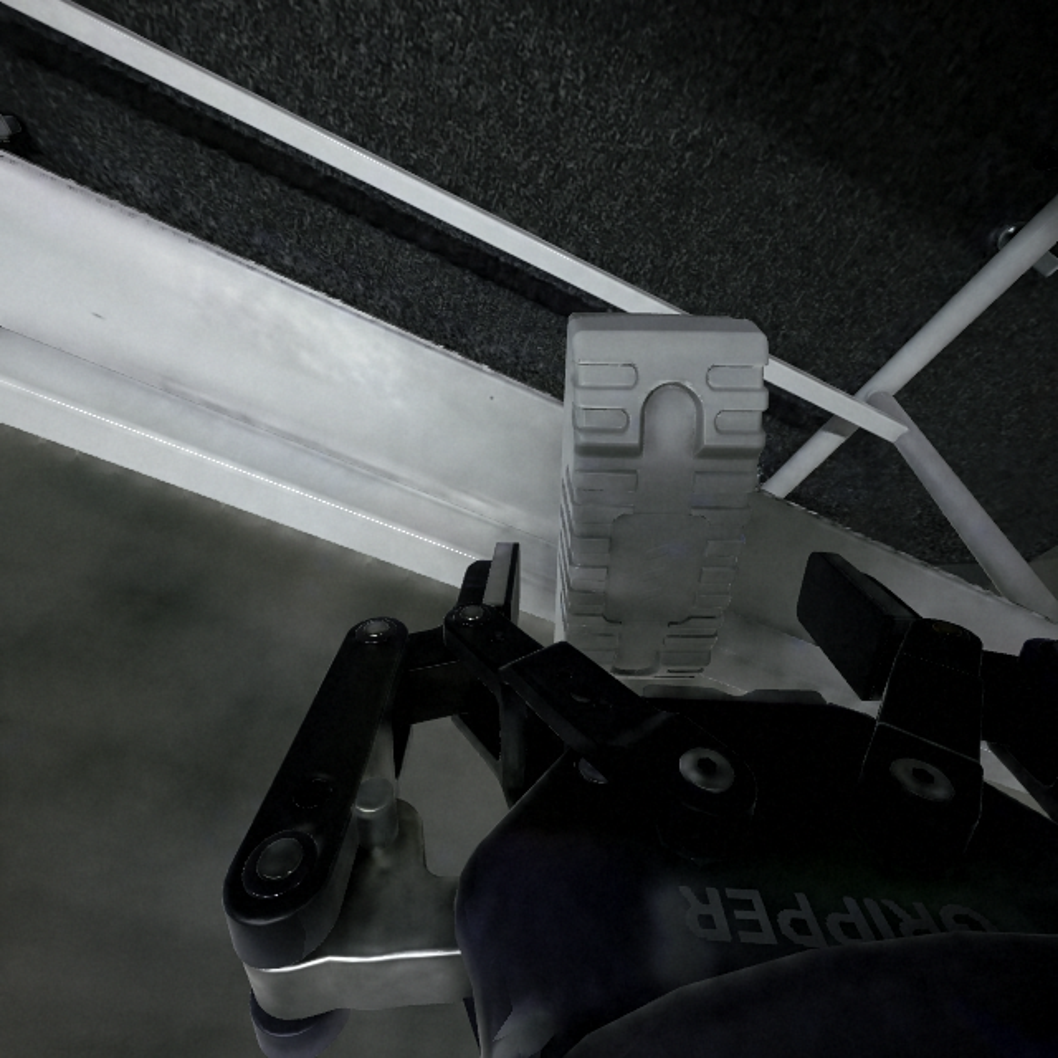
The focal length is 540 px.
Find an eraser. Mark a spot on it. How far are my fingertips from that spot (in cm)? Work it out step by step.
Where the fingertips would meet: pixel (652, 560), depth: about 16.6 cm
Eraser: pixel (665, 488), depth: about 15.5 cm
Forward = object depth - fingertip depth = 15.5 - 16.6 = -1.1 cm
Right of the fingertips: about 0.2 cm
Down from the fingertips: about -2.1 cm
Total distance = sqrt(forward^2 + right^2 + down^2) = sqrt((-1.1)^2 + 0.2^2 + (-2.1)^2) = 2.4 cm
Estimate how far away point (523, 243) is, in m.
0.58
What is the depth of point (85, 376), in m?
0.21
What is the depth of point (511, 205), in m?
0.75
